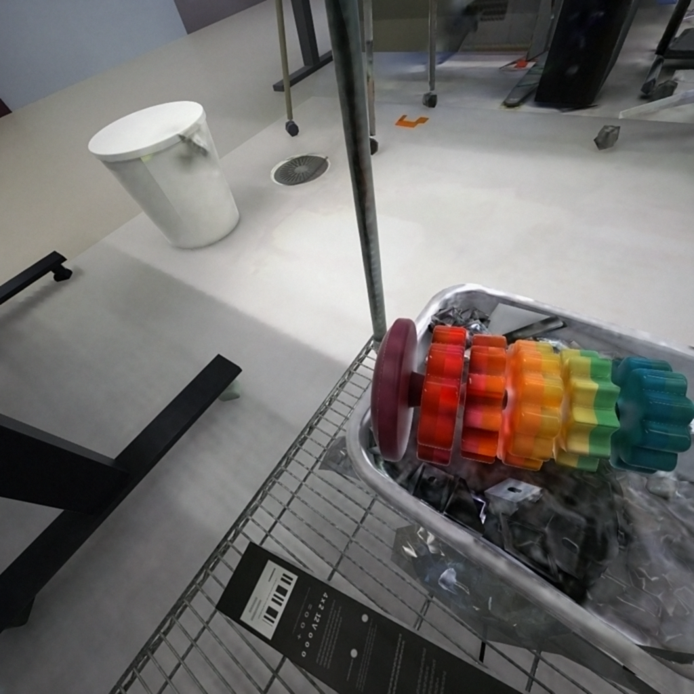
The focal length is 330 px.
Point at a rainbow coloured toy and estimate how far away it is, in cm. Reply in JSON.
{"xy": [385, 413], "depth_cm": 28.8}
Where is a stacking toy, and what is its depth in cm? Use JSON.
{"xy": [435, 400], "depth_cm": 27.7}
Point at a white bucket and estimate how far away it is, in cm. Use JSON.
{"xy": [195, 209], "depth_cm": 101.4}
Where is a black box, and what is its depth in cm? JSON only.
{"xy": [345, 626], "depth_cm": 29.5}
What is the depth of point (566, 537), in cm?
29.5
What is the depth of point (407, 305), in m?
0.828
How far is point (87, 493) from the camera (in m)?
0.538
